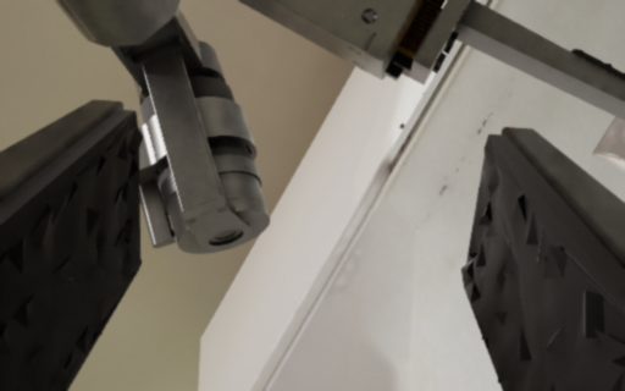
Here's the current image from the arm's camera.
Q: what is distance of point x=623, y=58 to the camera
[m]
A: about 1.217 m
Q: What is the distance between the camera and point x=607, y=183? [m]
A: about 1.261 m
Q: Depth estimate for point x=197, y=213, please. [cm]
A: about 42.6 cm
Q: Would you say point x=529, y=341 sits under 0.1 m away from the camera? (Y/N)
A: Y
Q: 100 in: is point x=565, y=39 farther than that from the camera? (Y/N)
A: N
